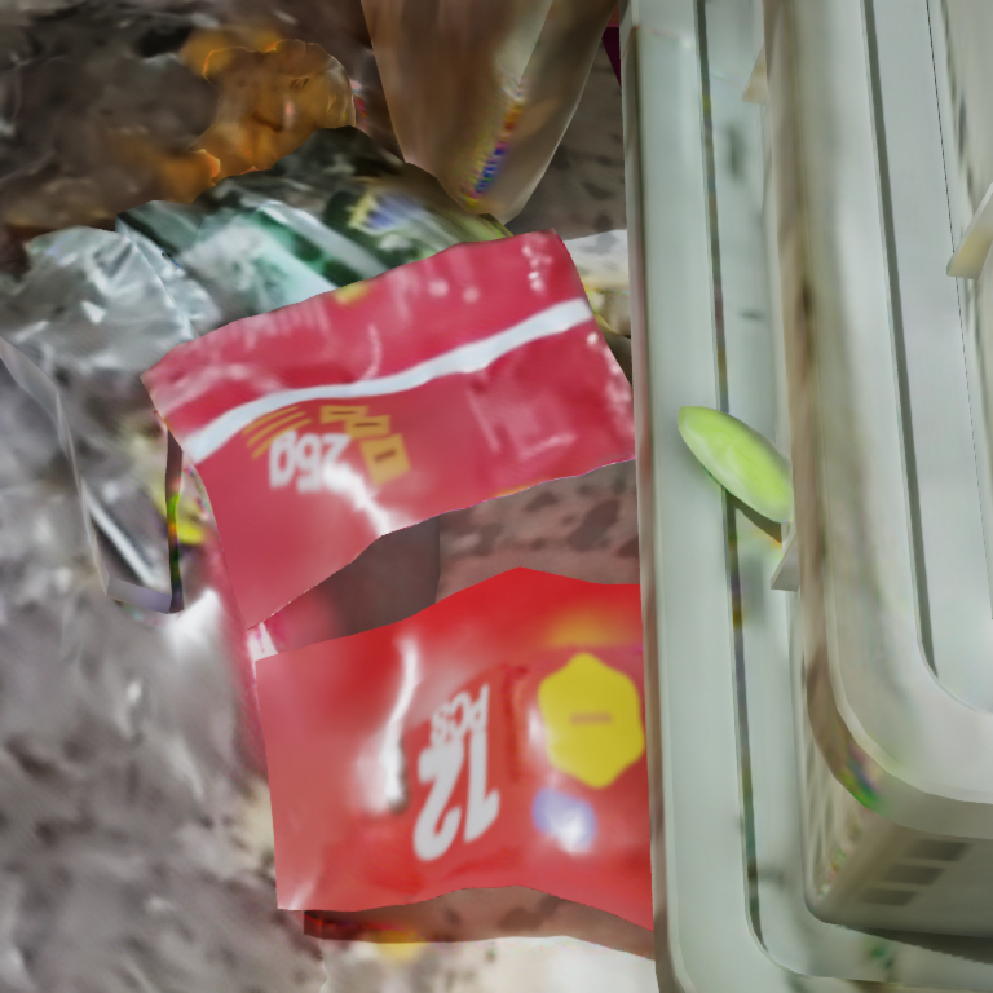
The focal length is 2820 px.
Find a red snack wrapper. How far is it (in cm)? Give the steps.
Pixel: (420, 422)
Endpoints: (206, 489), (594, 318)
Apparent span = sqrt((594 - 206)^2 + (489 - 318)^2) = 424 px
Real span: about 14.6 cm
Depth = focal length * real span / apparent span = 2820 * 14.6 / 424 = 97.1 cm
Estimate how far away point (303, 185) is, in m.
1.074
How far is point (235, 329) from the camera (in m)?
1.006
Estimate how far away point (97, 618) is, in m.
0.979
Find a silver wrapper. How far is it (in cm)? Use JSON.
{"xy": [73, 317], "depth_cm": 102.6}
